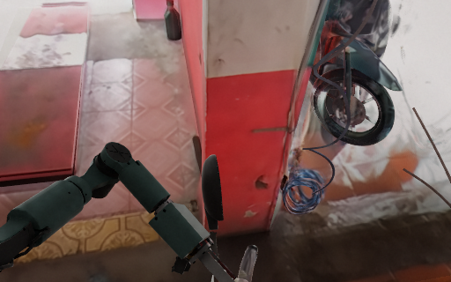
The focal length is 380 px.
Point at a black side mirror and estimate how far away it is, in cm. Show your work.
Pixel: (207, 179)
Opposite edges: (208, 156), (215, 229)
Size in pixels = √((215 − 208)² + (229 − 156)²) = 73 px
Real size ≈ 15.5 cm
Depth = focal length × real size / size in pixels = 380 × 15.5 / 73 = 80.7 cm
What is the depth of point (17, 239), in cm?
47.5
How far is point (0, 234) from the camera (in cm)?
47.0
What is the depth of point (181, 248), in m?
0.56
